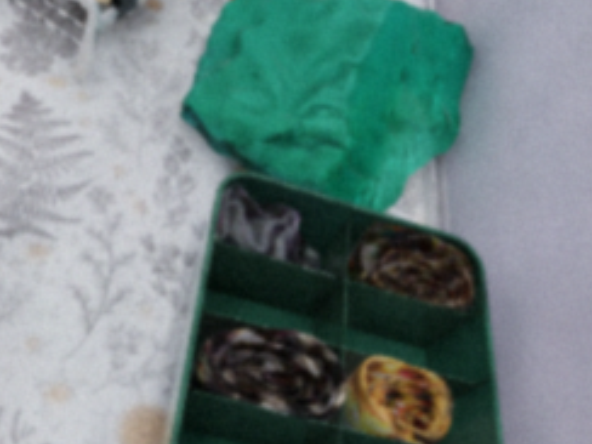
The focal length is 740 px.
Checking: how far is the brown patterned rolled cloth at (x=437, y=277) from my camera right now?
635 mm

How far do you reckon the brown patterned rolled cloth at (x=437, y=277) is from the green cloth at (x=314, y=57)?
263 mm

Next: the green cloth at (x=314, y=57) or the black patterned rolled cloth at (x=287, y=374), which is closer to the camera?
the black patterned rolled cloth

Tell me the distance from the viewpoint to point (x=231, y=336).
525 mm

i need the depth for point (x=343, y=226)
628 mm

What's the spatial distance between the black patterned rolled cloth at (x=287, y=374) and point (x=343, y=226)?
156 mm

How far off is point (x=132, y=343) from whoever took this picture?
564 mm

